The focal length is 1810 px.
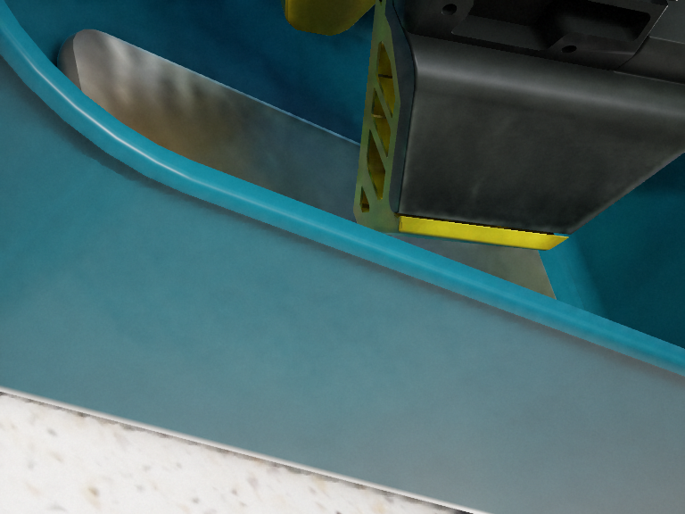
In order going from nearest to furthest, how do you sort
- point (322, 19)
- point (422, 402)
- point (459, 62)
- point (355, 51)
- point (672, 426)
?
point (459, 62) < point (422, 402) < point (672, 426) < point (322, 19) < point (355, 51)

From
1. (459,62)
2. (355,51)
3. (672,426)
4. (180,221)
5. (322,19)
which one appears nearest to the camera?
(180,221)

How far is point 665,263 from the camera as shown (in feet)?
1.426

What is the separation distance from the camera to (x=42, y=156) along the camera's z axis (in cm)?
24.5

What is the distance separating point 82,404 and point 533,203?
86mm

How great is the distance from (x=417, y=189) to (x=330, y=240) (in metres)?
0.048

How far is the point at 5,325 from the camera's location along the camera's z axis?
27.0 cm

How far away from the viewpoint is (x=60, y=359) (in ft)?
0.921

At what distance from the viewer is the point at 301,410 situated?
12.11 inches

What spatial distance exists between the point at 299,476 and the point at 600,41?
0.097m

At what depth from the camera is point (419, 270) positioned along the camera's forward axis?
273 mm

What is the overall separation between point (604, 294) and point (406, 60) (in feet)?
0.554

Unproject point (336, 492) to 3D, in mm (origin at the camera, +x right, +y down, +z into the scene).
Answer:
(-1, 44, 337)

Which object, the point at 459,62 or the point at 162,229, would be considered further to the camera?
the point at 459,62

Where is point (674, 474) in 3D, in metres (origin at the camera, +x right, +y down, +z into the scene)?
(0.065, 0.043, 0.355)

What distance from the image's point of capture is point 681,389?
32.5 cm

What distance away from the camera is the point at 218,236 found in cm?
26.1

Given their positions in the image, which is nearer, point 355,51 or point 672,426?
point 672,426

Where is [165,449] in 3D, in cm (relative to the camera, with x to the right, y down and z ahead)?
(-3.0, 3.3, 31.1)

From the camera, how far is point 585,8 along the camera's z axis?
0.983 ft

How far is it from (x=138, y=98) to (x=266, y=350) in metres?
0.084
